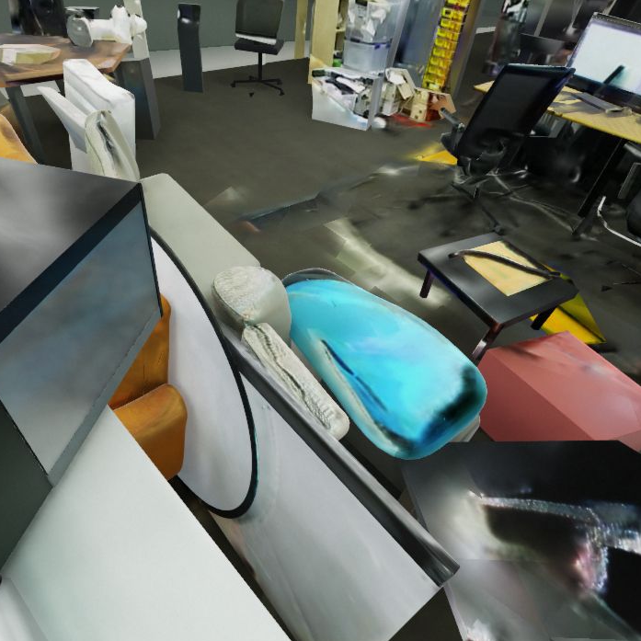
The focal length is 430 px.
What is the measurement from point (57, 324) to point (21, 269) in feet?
0.243

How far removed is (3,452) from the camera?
442mm

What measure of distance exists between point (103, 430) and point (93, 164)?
1.313 meters

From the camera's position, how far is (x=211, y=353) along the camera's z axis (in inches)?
42.77

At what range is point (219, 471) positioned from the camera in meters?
1.311

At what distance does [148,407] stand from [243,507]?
0.403 metres

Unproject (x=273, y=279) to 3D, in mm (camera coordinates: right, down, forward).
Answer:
(-118, -102, 1046)

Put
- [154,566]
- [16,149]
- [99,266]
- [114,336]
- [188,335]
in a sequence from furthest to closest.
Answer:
[16,149], [188,335], [114,336], [99,266], [154,566]

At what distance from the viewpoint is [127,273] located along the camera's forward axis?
2.080 ft

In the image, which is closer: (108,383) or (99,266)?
(99,266)

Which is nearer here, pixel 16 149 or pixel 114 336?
pixel 114 336

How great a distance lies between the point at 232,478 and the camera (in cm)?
125.1

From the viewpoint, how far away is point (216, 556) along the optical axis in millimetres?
522

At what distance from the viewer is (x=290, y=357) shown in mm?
990

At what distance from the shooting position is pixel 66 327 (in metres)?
0.509

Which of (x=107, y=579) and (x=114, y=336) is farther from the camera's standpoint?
(x=114, y=336)

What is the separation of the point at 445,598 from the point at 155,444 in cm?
110.9

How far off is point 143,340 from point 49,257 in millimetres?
287

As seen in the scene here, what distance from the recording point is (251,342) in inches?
39.31

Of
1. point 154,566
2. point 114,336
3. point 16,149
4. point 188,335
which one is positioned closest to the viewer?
point 154,566

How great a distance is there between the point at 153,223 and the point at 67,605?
1.569 meters

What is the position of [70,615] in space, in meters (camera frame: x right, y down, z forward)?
(-0.279, 0.328, 0.464)

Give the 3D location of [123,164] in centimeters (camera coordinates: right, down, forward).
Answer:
(-73.0, -57.6, 155.6)
